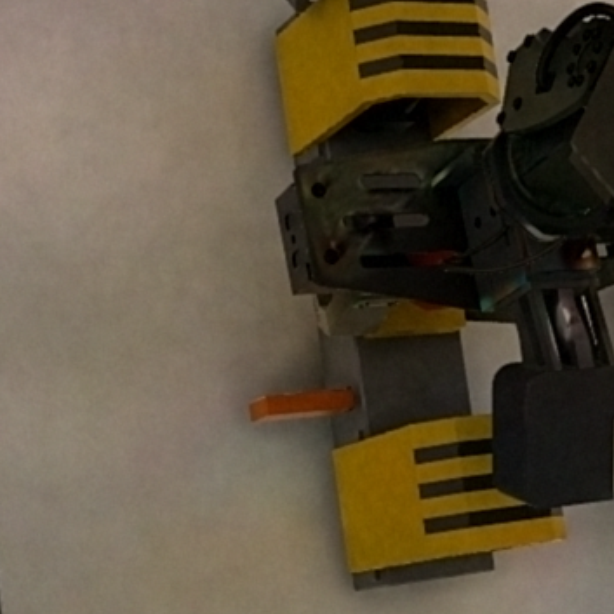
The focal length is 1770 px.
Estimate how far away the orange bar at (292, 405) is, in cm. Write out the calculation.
Actual span ≈ 4.2 cm
Opposite edges: (249, 409), (354, 400)
Span in pixels = √((354 - 249)² + (409 - 400)²) = 105 px
Depth = focal length · actual span / span in pixels = 1770 · 4.2 / 105 = 70.8 cm
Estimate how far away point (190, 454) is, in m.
0.701
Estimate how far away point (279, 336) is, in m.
0.726
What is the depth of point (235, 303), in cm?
71.9
